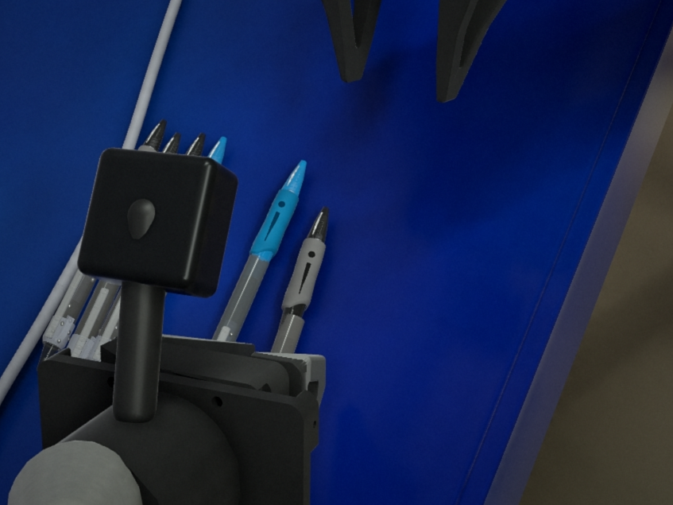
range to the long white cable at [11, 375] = 51.6 cm
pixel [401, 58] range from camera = 56.2 cm
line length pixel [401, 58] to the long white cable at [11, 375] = 24.6 cm
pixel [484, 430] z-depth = 45.5 cm
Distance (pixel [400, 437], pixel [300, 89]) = 19.8 cm
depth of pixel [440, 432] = 45.8 cm
